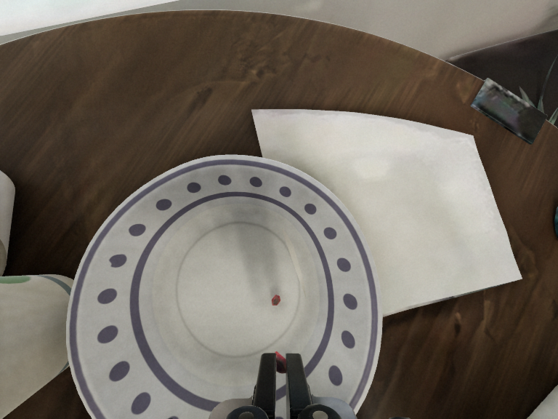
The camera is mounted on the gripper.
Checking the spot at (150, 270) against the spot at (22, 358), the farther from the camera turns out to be the spot at (150, 270).
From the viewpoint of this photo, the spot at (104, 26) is 17.0 cm away.
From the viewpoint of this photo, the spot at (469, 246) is 14.5 cm away.
